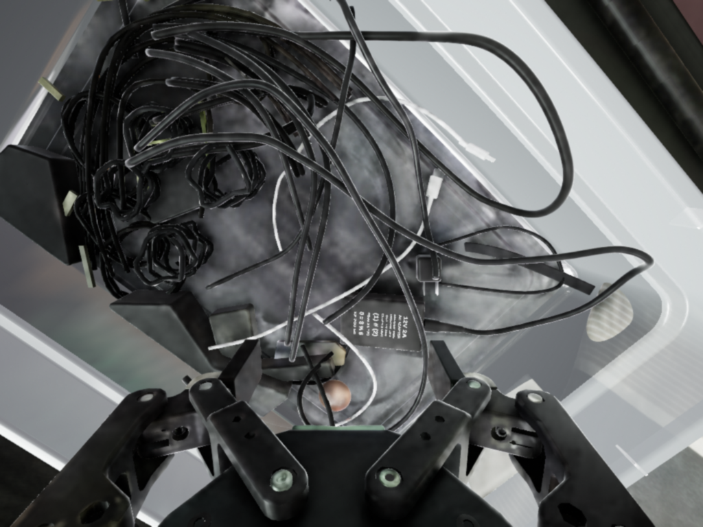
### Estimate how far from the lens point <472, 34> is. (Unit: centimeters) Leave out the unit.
16.9

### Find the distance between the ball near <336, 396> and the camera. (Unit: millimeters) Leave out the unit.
324

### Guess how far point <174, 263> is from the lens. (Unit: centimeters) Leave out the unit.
33.8

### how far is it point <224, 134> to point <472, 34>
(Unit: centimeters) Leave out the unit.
15.2

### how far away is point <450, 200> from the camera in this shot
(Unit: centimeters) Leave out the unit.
31.6

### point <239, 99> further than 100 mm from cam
Yes

